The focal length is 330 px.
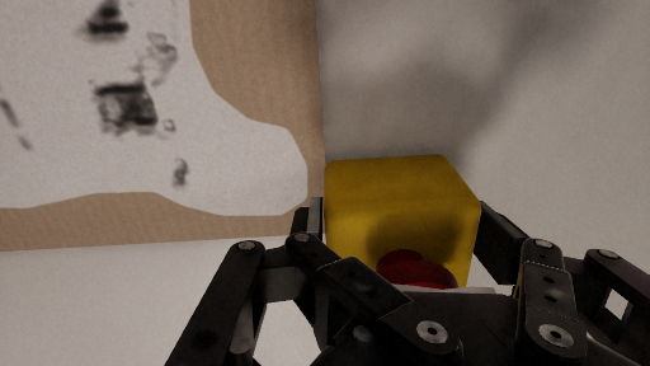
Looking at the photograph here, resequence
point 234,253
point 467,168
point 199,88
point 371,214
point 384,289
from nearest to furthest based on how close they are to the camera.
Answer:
point 384,289 → point 234,253 → point 371,214 → point 199,88 → point 467,168

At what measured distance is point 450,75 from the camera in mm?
167

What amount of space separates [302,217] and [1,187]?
0.624ft

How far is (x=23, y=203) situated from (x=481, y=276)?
0.995ft

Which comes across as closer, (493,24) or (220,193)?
(493,24)

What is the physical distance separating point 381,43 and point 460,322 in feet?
0.42

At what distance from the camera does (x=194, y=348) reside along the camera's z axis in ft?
0.24

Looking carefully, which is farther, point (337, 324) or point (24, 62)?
point (24, 62)

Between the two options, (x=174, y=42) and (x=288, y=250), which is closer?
(x=288, y=250)

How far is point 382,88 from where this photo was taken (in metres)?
0.17

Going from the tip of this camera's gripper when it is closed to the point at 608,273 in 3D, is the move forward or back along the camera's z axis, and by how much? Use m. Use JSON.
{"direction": "back", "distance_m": 0.066}

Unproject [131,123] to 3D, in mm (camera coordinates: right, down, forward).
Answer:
(-104, -32, 176)

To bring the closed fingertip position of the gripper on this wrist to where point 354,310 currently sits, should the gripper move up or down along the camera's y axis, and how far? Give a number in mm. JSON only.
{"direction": "down", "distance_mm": 17}

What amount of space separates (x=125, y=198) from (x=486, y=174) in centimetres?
21.8

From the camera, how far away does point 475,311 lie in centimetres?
8.6

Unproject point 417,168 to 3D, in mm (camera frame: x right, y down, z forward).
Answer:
(47, -8, 169)

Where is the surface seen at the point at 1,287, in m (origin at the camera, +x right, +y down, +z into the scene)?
(-0.237, 0.077, 0.241)

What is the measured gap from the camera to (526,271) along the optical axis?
0.10 m

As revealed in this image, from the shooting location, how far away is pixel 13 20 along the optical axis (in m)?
0.15

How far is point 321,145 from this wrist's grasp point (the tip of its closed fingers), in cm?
5.2

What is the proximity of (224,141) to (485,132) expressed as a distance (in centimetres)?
14.4

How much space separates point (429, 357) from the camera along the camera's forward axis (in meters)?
0.06

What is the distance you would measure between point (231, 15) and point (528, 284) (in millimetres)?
156

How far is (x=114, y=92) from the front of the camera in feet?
0.55

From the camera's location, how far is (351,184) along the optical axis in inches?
6.24

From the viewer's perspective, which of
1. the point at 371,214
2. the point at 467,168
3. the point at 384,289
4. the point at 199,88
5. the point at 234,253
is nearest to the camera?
the point at 384,289

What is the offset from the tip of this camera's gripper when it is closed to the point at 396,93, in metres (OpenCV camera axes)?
(0.003, -0.062, 0.001)
